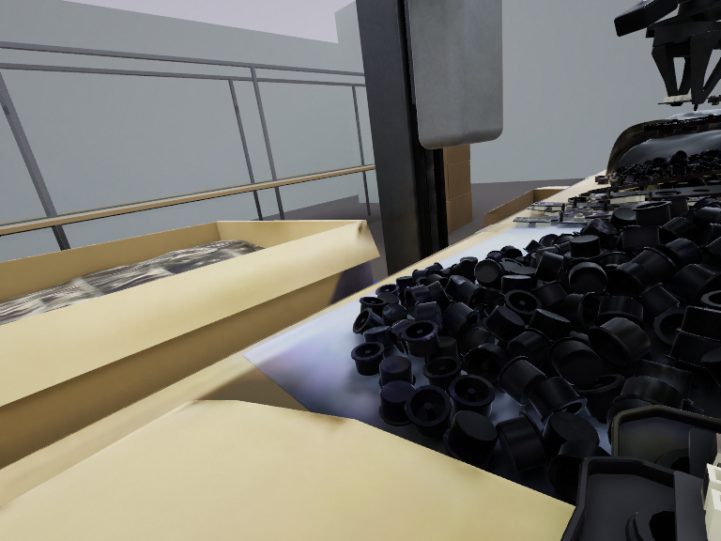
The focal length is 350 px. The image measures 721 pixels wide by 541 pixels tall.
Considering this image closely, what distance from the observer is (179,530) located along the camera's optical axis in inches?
4.47

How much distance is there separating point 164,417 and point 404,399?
125mm

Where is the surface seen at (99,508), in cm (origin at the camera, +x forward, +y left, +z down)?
(12.8, 9.6, 8.8)

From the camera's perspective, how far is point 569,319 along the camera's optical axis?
7.20 inches

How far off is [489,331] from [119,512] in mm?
177

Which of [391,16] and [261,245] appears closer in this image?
[261,245]

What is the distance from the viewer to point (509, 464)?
13.6cm

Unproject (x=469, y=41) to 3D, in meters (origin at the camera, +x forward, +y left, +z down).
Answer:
(0.536, -0.168, -0.352)

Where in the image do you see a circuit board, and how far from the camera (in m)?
(522, 223), 0.480 m

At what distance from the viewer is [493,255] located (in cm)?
32.1

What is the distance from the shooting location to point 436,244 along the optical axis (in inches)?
29.63

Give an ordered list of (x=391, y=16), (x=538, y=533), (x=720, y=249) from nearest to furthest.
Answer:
(x=538, y=533) < (x=720, y=249) < (x=391, y=16)

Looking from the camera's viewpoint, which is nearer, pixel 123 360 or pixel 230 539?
pixel 230 539

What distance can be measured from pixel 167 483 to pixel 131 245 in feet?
1.569

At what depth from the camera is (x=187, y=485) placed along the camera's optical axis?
0.132m

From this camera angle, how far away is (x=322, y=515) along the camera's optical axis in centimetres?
11.1

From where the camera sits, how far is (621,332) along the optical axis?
142 millimetres

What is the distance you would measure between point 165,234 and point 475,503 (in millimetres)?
568
